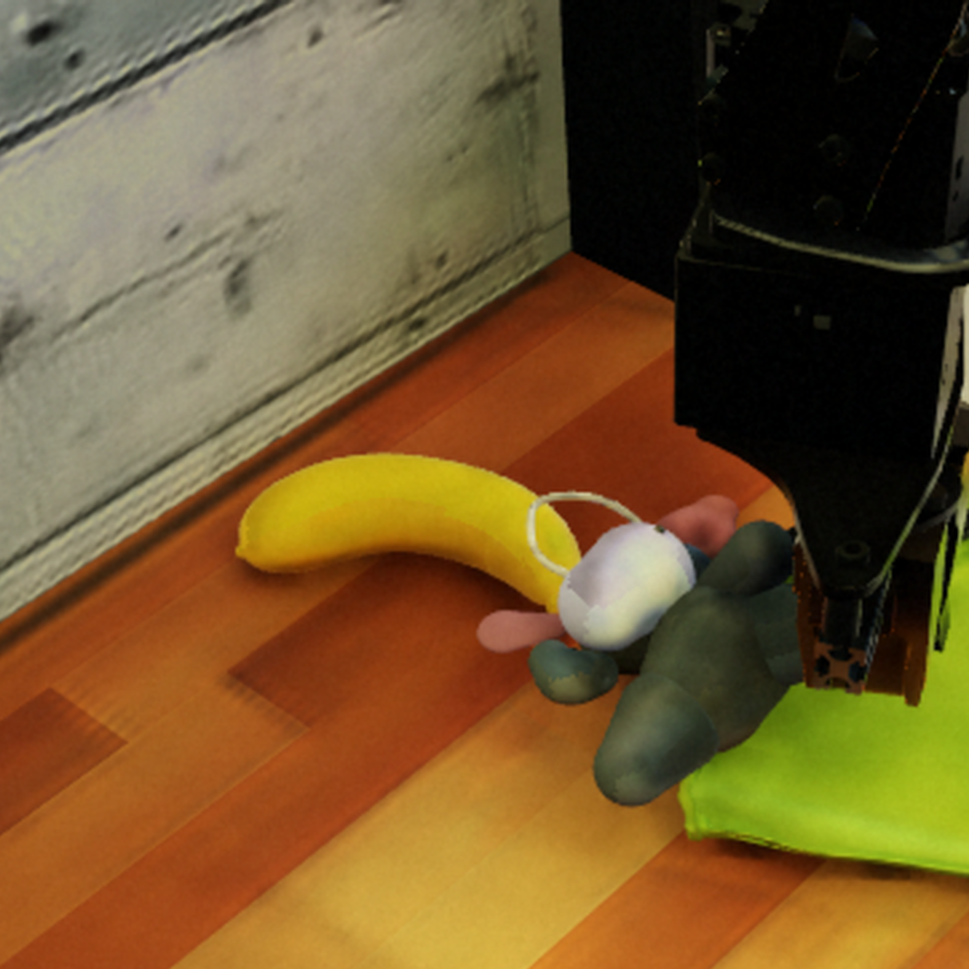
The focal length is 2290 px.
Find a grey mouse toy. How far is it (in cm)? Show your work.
Position in the image: (697, 606)
Endpoints: (546, 696), (765, 520)
Apparent span = √((765 - 546)² + (696 - 520)²) = 281 px
Actual span ≈ 5.8 cm
Depth = focal length · actual span / apparent span = 2290 · 5.8 / 281 = 47.3 cm
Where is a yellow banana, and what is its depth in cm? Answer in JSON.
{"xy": [333, 515], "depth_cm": 56.5}
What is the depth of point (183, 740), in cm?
54.2
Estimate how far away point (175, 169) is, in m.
0.542
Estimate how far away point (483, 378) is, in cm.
63.2
